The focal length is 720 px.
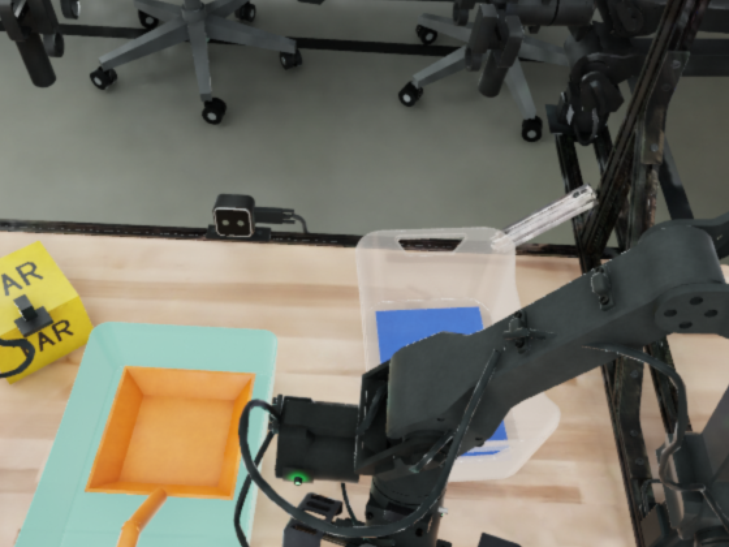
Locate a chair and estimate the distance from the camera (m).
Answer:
(211, 107), 2.294 m

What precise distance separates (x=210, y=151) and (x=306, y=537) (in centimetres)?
184.1

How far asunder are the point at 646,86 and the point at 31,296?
642 mm

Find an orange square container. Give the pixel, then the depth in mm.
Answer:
[195,417], 730 mm

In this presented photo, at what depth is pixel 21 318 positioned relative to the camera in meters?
0.72

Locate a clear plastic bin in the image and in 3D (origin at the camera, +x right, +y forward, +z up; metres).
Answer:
[382, 255], at (0.019, 0.784, 0.019)

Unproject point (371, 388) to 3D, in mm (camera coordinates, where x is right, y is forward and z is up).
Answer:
(5, 513, -82)

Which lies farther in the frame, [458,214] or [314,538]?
[458,214]

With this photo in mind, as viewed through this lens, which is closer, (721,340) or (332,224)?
(721,340)

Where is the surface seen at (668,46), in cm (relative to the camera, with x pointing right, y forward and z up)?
(27.4, 64.2, 20.5)

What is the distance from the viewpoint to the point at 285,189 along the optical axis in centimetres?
215.7

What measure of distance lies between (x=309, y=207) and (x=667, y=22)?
1527 millimetres

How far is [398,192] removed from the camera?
7.095 ft

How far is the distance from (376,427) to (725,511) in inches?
10.33

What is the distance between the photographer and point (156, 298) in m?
0.83

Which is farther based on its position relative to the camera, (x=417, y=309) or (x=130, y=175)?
(x=130, y=175)

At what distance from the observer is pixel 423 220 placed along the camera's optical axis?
6.852 ft

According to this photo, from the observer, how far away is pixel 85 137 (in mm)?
2283

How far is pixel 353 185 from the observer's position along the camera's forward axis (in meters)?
2.17

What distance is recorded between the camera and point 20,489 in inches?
26.98
